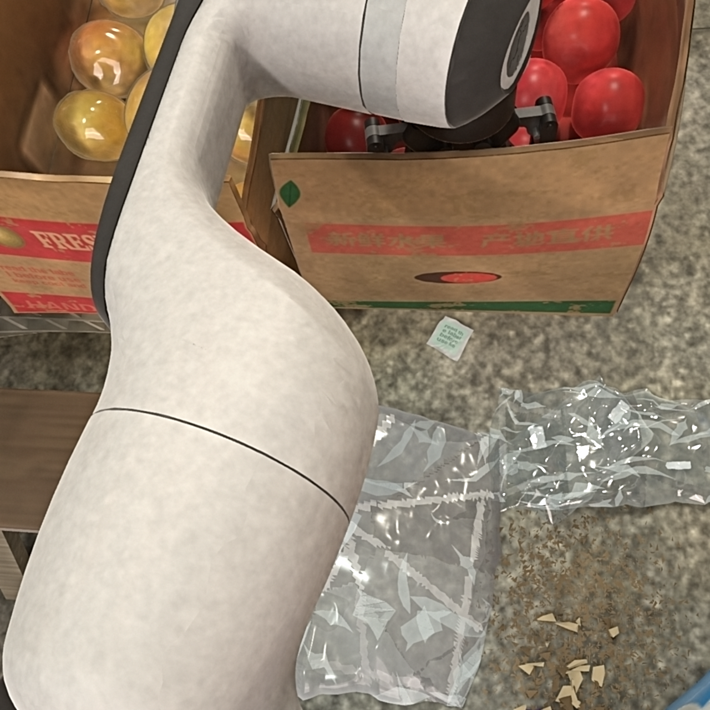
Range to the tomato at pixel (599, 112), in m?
0.775 m
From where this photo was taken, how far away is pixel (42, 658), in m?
0.291 m
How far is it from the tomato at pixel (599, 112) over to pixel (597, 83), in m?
0.026 m
